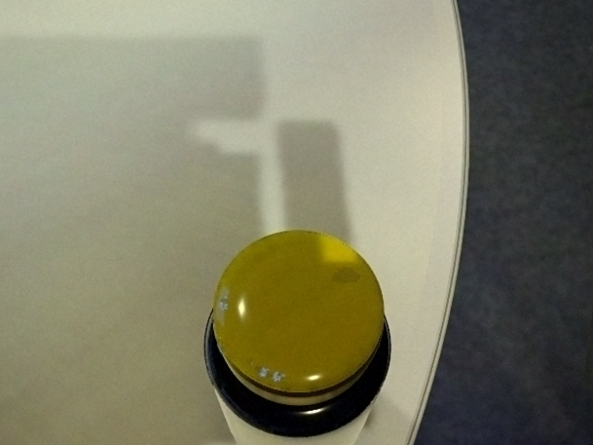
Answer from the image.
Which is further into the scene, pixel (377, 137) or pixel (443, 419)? Probably pixel (443, 419).
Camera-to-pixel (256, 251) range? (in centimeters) About 17.8 cm.
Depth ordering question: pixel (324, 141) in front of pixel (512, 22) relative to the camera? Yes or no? Yes
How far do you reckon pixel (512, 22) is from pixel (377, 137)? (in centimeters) Around 148.6 cm, point to point.
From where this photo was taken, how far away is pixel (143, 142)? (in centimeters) Somewhere near 31.7 cm.
